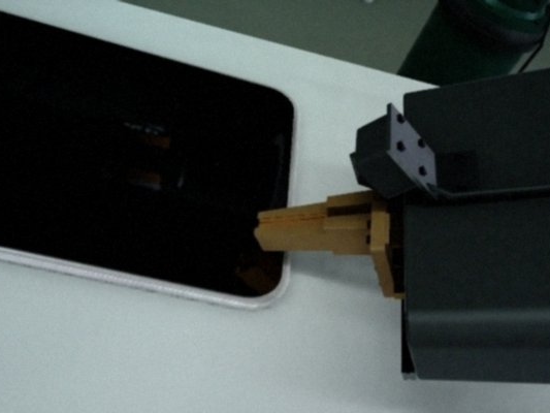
(1) Could you figure out which of pixel [427, 115] and pixel [235, 125] is farther away?
(A) pixel [235, 125]
(B) pixel [427, 115]
Solution: (A) pixel [235, 125]
(2) Has pixel [62, 140] got more than 0.65 m of space between it and the camera?
(A) No
(B) Yes
Solution: (A) No
(3) How far is pixel [67, 36] from where the picture was taken?
(A) 0.23 m
(B) 0.34 m
Solution: (B) 0.34 m
(4) distance camera pixel [155, 22]
(A) 1.18 m
(B) 0.56 m
(C) 0.38 m
(D) 0.81 m
Solution: (C) 0.38 m
(5) Guess how far pixel [321, 368] is from the lens.
(A) 0.26 m
(B) 0.18 m
Solution: (A) 0.26 m
(6) If I drew a straight line from pixel [67, 36] to pixel [321, 368], how long would it be?
(A) 0.17 m
(B) 0.08 m
(C) 0.25 m
(D) 0.12 m
Solution: (C) 0.25 m
(7) Work out how far pixel [89, 308] is from the camera's viewpoint.
(A) 1.14 m
(B) 0.53 m
(C) 2.45 m
(D) 0.25 m
Solution: (D) 0.25 m
(8) What's the as-the-crow-flies distance from pixel [155, 22] to pixel [62, 140]?
(A) 0.28 m
(B) 0.13 m
(C) 0.06 m
Solution: (B) 0.13 m
